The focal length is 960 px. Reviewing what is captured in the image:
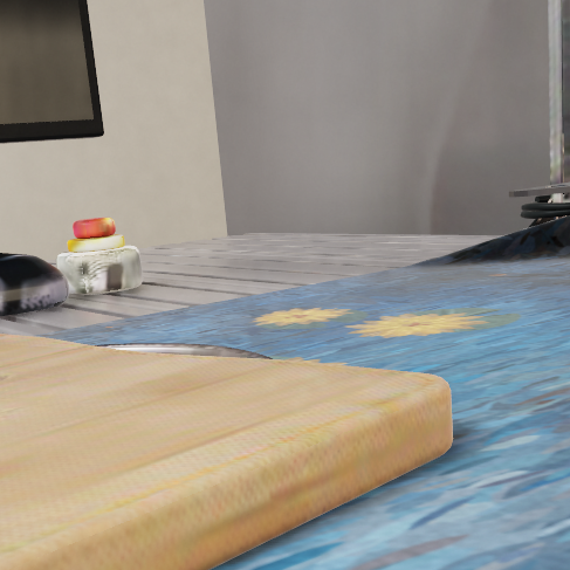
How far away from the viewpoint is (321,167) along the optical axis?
102.2cm

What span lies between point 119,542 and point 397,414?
0.07m

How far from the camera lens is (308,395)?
221mm

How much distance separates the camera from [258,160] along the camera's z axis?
1.11 metres

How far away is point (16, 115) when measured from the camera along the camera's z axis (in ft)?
2.82

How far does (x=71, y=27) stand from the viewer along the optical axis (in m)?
0.89

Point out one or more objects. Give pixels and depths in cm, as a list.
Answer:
- emergency stop button [96, 244]: 62.9 cm
- computer mouse [22, 289]: 56.1 cm
- wooden cutting board [159, 465]: 17.6 cm

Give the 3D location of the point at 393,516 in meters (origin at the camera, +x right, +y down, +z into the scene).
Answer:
(0.021, 0.045, 0.184)

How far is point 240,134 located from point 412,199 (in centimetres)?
29.3

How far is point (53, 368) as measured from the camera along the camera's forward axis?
0.28m

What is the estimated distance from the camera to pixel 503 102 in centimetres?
81.3

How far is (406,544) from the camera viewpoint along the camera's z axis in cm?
17.0

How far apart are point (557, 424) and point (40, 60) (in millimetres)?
730

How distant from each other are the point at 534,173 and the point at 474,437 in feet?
1.96

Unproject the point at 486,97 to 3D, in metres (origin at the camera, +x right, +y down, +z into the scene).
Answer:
(0.169, -0.154, 0.828)
